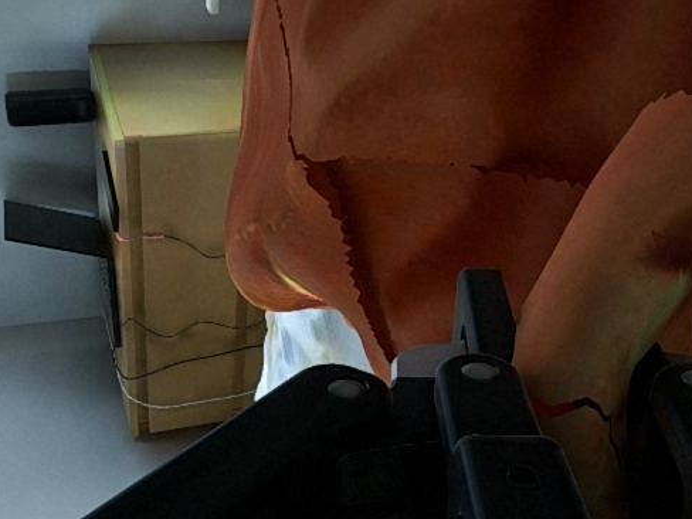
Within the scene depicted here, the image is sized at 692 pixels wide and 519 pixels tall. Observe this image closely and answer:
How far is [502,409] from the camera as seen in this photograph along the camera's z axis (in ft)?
0.37

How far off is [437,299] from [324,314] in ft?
1.47

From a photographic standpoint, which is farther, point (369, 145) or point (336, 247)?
point (336, 247)

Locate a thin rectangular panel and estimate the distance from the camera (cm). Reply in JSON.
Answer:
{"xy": [43, 240], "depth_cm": 201.2}

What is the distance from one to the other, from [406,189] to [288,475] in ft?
0.55

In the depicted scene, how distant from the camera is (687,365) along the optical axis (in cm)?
12.7

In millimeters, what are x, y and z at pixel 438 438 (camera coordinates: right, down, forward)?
(12, 24, 120)

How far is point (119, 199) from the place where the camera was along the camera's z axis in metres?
1.79

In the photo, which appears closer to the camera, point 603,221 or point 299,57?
point 603,221

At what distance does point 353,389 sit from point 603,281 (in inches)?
1.51

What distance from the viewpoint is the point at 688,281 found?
0.13m

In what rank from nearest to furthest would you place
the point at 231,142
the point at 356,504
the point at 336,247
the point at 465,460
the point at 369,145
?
the point at 465,460, the point at 356,504, the point at 369,145, the point at 336,247, the point at 231,142

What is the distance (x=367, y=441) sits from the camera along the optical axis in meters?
0.12

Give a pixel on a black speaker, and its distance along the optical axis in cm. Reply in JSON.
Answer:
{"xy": [23, 104], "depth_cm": 199.6}

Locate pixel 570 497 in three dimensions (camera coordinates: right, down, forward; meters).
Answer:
(0.023, 0.024, 0.091)

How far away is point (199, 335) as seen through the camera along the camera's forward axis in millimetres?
2062

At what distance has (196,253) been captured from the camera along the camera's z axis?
6.332 ft

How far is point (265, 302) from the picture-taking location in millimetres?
369

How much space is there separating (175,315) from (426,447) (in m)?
1.93
